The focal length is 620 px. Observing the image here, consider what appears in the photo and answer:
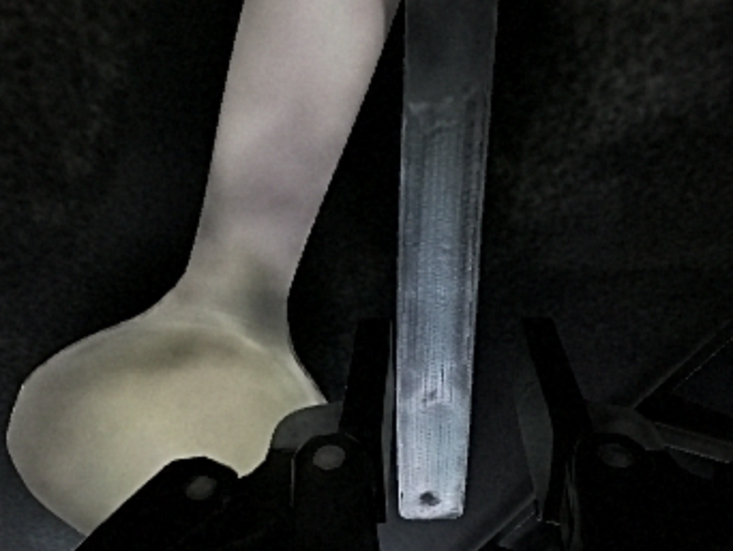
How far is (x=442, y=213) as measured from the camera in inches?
4.43

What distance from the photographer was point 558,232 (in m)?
0.139

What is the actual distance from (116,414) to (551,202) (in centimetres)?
12.6

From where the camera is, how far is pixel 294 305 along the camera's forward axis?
158 mm

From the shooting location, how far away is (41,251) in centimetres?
15.0

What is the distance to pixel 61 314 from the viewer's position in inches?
6.47

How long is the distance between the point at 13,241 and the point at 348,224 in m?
0.078

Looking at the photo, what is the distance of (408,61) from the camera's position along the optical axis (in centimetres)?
8.7

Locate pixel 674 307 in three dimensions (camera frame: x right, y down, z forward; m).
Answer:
(0.079, 0.008, 0.153)

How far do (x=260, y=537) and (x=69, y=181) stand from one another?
8.8cm

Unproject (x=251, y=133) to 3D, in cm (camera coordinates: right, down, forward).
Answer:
(-1.8, -2.2, 9.8)

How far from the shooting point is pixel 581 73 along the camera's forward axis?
0.372 ft

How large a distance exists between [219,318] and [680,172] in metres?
0.105

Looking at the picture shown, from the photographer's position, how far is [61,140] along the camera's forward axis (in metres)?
0.130

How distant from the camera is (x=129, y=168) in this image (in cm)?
13.3

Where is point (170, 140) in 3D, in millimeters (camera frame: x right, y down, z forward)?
(-39, -28, 128)
